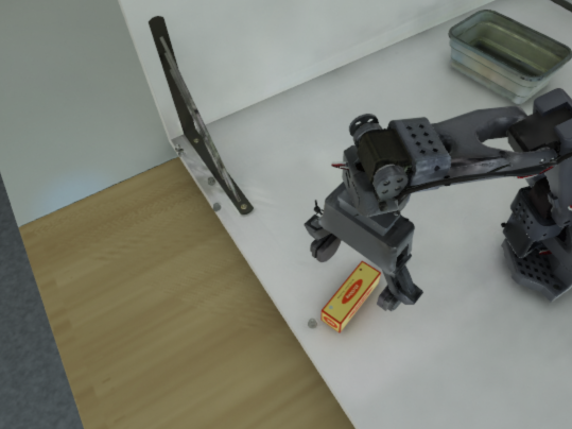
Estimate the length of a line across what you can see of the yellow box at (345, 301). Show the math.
Physical span ~ 8.4 cm
Edges: (328, 324), (372, 267)
Apparent span = sqrt((372 - 328)**2 + (324 - 267)**2) = 72 px
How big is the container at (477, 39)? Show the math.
Physical span ~ 17.3 cm
Edges: (450, 28), (550, 79)
Apparent span = sqrt((550 - 450)**2 + (79 - 28)**2) = 112 px
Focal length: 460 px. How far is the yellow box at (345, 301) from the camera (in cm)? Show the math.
Depth = focal length * physical span / apparent span = 460 * 8.4 / 72 = 53.7 cm
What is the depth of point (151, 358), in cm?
53.1
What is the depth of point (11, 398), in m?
1.24
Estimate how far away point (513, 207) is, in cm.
50.5
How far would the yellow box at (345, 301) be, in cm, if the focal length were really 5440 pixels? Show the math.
Depth = focal length * physical span / apparent span = 5440 * 8.4 / 72 = 634.7 cm
